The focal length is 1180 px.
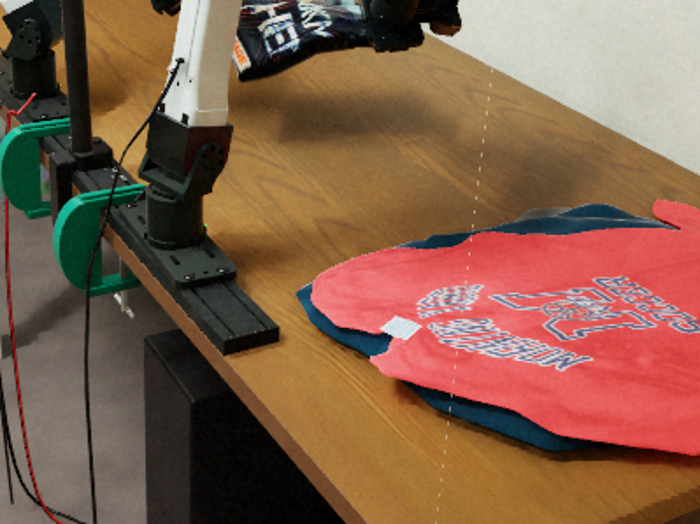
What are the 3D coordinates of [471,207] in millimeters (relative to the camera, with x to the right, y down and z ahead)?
(156, -70, 1516)

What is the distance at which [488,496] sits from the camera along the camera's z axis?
3.320ft

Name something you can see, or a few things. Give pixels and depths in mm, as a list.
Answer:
- dark blue cloth (544, 440): 1060 mm

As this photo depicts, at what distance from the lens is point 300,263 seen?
1.354 meters

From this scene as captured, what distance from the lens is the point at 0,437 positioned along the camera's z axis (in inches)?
87.41

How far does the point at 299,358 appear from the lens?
118.2 centimetres

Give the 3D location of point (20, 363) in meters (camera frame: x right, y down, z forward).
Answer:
(-0.675, 0.208, 2.435)

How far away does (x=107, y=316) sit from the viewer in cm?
261.7

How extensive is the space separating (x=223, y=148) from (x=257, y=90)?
576 millimetres

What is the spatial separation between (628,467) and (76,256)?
70.4 centimetres

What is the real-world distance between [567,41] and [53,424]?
3.927ft

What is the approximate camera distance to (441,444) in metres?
1.072

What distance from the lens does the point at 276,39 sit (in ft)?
5.246

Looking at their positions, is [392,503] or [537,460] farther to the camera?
[537,460]

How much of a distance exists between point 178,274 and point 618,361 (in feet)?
1.525

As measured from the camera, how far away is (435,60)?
202.9 cm
